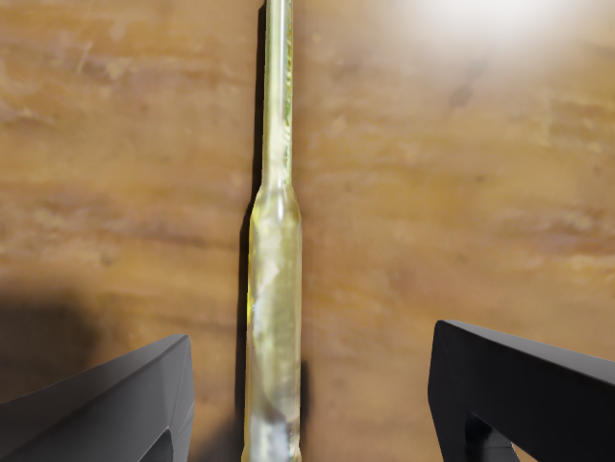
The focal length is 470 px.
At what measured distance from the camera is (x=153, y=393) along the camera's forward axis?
52 millimetres

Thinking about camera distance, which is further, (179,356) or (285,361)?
(285,361)

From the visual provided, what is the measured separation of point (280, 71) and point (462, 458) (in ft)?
0.264

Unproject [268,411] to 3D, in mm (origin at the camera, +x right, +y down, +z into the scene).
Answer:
(-9, 41, 106)

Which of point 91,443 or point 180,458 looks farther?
point 180,458

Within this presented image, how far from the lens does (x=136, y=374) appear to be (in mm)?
47

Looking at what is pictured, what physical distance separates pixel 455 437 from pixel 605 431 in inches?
1.21

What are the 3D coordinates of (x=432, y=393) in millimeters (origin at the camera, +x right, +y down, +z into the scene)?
(19, 25, 73)

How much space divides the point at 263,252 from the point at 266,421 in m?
0.038

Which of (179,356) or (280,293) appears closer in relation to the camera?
(179,356)

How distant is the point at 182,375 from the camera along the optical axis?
6.7cm

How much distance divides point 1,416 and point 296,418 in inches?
3.34

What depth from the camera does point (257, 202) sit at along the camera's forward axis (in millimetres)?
105

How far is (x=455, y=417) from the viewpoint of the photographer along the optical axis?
2.51 inches

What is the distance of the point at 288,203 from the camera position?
10.4 centimetres

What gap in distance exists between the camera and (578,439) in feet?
0.129

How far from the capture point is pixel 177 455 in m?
0.063
